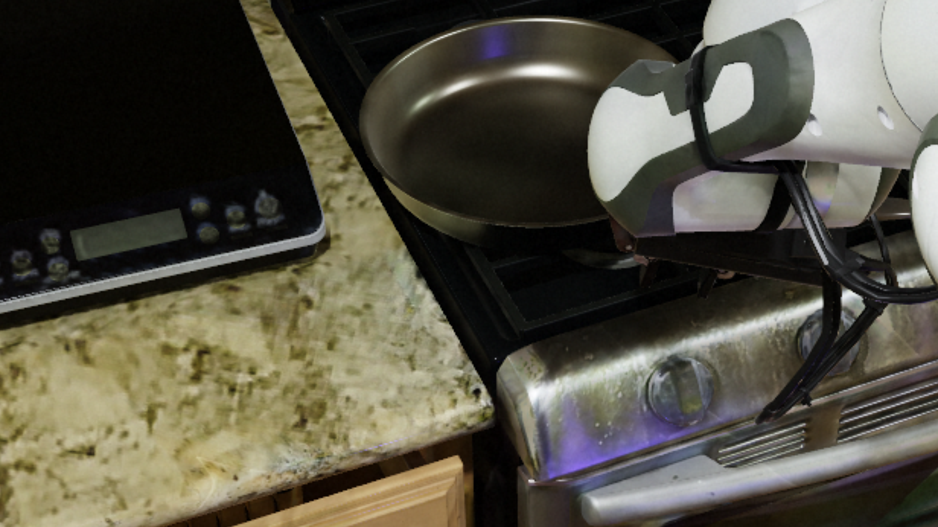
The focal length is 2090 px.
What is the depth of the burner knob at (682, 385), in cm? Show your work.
Actual size ≈ 5.1 cm
Opposite edges: (682, 357), (682, 426)
Size in pixels = 426 − 357 = 69 px
Distance from the camera = focal length × actual size / size in pixels = 2090 × 5.1 / 69 = 154.5 cm
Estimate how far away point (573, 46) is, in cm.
174.5
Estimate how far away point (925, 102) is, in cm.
94.6
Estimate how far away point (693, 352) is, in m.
1.548
